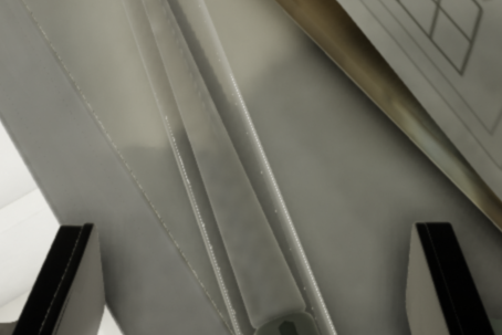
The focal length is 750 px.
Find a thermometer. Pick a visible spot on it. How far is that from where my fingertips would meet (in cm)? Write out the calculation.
Where the fingertips would meet: at (256, 248), depth ≈ 15.5 cm
Thermometer: at (236, 244), depth ≈ 15.0 cm
Forward = object depth − fingertip depth = 15.0 − 15.5 = -0.5 cm
Right of the fingertips ≈ -0.4 cm
Down from the fingertips ≈ -0.2 cm
Distance = √(forward² + right² + down²) = √((-0.5)² + (-0.4)² + (-0.2)²) = 0.7 cm
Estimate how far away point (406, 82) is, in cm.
15.5
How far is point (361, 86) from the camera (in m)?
0.18
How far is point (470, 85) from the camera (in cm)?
13.5
